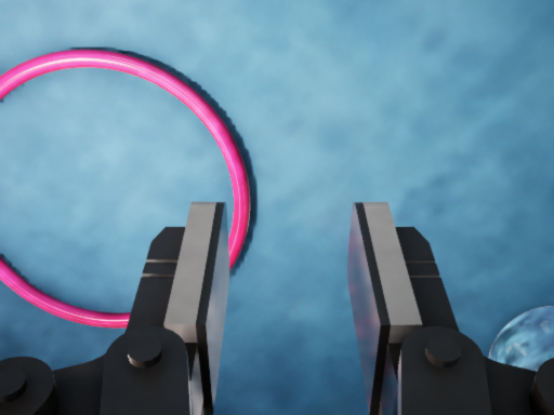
**Question:** Where along the depth axis is the point at <169, 185>, counting from the camera?
1: 47.4 cm 2: 26.3 cm
**Answer:** 2

**Question:** Is the pink ring at <196, 104> farther from the camera than the point at <396, 276>, or is it the other way around?
1: the point at <396, 276> 2: the pink ring at <196, 104>
**Answer:** 2

**Question:** Can you tell me which is farther away, the point at <4, 401> or the point at <7, 115>?
1: the point at <4, 401> 2: the point at <7, 115>
**Answer:** 2

**Question:** Please give distance of the pink ring at <196, 104> from the point at <396, 276>.
1: 14.7 cm 2: 9.5 cm 3: 22.6 cm 4: 34.9 cm
**Answer:** 1

**Question:** how far is the point at <4, 401> from the point at <7, 115> in real life
1: 37.6 cm 2: 75.8 cm 3: 18.7 cm 4: 9.3 cm
**Answer:** 3

**Question:** Give me the range from the camera to the point at <259, 332>.
1: 62.1 cm 2: 29.0 cm 3: 42.4 cm
**Answer:** 2

